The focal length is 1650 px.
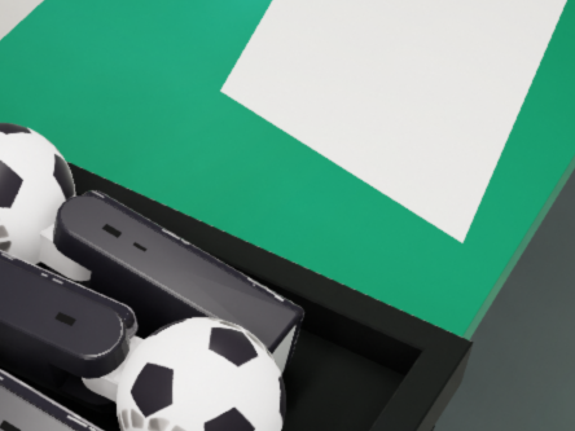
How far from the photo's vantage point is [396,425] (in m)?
0.666

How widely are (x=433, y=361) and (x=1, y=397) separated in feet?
0.604

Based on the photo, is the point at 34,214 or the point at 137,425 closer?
the point at 137,425

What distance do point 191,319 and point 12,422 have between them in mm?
79

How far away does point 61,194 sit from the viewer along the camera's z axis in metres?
0.698

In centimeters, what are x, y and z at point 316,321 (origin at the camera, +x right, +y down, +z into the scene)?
(1.3, 4.6, 71.5)

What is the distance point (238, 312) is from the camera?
0.665m

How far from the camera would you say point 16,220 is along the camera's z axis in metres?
0.684

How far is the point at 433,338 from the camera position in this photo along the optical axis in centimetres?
70.0

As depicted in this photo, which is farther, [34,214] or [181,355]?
[34,214]

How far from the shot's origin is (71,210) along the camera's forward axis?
687 millimetres

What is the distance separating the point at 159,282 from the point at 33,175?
7.3 centimetres

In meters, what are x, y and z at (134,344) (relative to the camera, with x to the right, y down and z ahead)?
(-0.060, 0.051, 0.647)

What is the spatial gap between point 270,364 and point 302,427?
65mm

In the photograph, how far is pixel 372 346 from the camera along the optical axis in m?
0.708

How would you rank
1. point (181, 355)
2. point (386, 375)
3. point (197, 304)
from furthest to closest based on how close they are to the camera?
point (386, 375)
point (197, 304)
point (181, 355)

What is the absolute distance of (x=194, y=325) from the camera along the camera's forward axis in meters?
0.629
